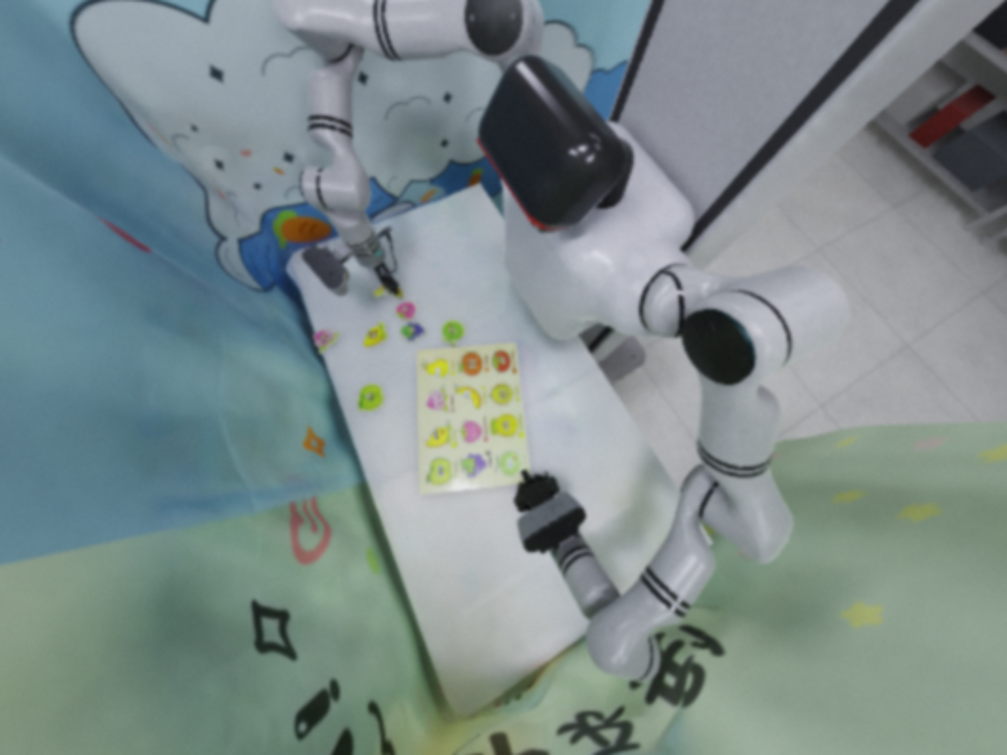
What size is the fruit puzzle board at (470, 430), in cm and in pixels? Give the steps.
Actual span ≈ 29.7 cm
Opposite edges: (464, 347), (475, 489)
Span in the image = √((475 - 464)² + (489 - 347)²) = 142 px
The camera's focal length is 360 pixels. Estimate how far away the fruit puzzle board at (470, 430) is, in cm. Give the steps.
Distance = focal length · actual span / span in the image = 360 · 29.7 / 142 = 75.3 cm
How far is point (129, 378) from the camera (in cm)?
32.7
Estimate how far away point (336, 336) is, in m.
0.809
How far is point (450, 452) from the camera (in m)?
0.736
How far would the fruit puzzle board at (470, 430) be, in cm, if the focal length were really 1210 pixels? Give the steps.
Distance = focal length · actual span / span in the image = 1210 · 29.7 / 142 = 253.1 cm
